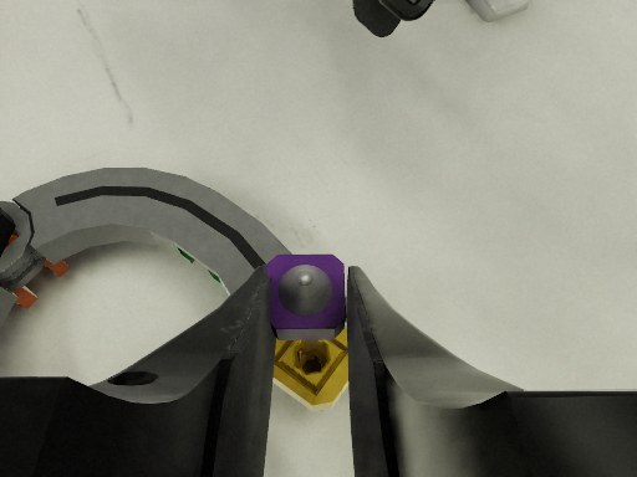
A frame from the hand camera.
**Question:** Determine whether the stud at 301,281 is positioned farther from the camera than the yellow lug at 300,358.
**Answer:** nope

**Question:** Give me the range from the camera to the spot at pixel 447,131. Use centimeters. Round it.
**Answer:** 28

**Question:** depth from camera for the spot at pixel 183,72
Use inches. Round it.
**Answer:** 12

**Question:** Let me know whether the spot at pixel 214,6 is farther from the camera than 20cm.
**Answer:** yep

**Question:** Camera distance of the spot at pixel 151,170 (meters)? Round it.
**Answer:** 0.22

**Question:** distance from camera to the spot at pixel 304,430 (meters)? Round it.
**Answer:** 0.21

